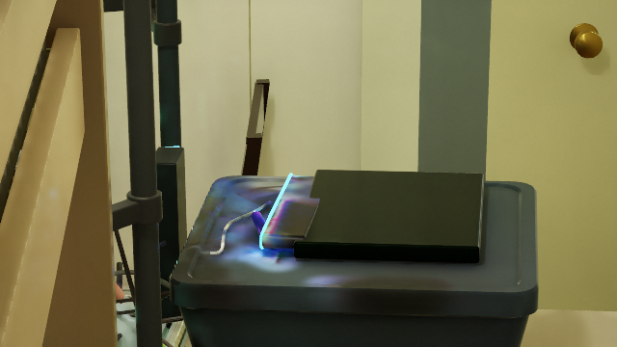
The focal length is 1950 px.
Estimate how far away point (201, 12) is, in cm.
362.7
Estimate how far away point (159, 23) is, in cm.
271.1
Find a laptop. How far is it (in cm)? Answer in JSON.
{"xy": [447, 231], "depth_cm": 238.2}
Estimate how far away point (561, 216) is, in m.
3.803
